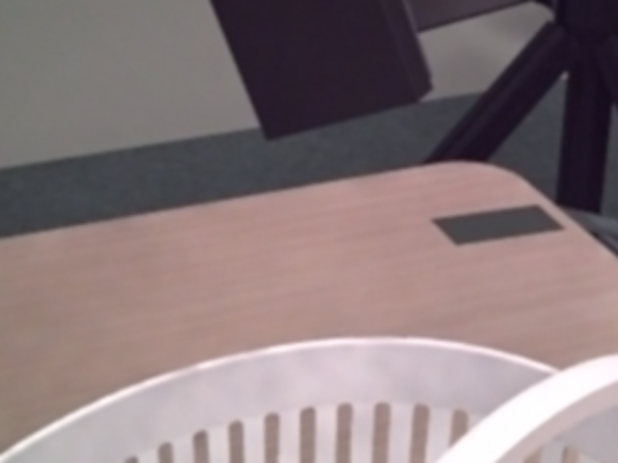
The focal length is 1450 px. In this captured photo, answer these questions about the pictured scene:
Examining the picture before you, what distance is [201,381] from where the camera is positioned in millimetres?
265

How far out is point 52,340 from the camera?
1.487 feet

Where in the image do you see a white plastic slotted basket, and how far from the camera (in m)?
[575,410], 0.176 m

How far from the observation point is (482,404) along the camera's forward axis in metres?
0.275

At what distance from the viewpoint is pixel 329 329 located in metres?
0.459

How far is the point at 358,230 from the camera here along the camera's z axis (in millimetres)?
517

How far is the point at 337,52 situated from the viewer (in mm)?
223

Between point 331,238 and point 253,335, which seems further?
point 331,238

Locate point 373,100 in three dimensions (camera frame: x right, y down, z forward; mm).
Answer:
(10, -20, 225)

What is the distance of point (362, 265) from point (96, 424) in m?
0.246

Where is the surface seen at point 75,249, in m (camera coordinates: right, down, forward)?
(-0.080, 0.006, 0.504)

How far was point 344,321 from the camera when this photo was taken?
463 mm

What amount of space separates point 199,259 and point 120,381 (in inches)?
2.98

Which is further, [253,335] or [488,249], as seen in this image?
[488,249]

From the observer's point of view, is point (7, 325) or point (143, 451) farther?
point (7, 325)

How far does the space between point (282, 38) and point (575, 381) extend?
7.8 centimetres

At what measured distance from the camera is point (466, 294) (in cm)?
47.9

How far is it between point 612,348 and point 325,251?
0.108 metres
